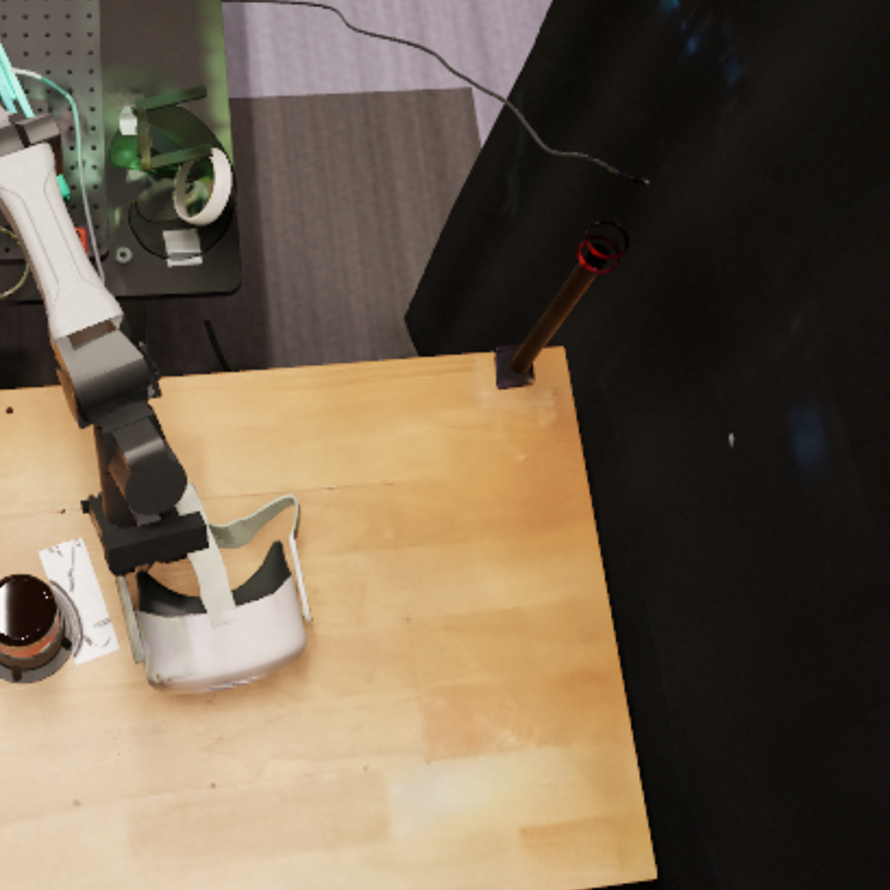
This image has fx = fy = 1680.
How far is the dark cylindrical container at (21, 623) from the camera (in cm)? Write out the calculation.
Real size ~ 8.2 cm
Edge pixels: (21, 575), (21, 657)
Size in pixels = 657 - 575 = 82 px
Distance = focal length * real size / size in pixels = 1680 * 8.2 / 82 = 168.0 cm
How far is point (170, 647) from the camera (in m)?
1.688
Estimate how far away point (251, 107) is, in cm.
298.7
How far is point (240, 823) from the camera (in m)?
1.713
